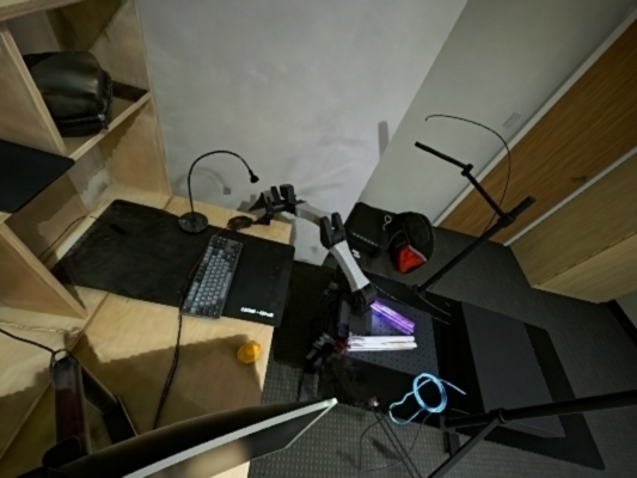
- The black desk mat at (x=157, y=258) vs the black monitor at (x=183, y=445): is the first one nearer the camera?
- No.
- Point (x=36, y=298) vs the keyboard at (x=209, y=283): is the first one nearer the camera?
- Yes.
- The bag at (x=409, y=236) vs point (x=326, y=105): is the first one nearer the camera?
- No.
- Point (x=461, y=104) vs the black lamp at (x=187, y=221): is the first one nearer the camera?
- No.
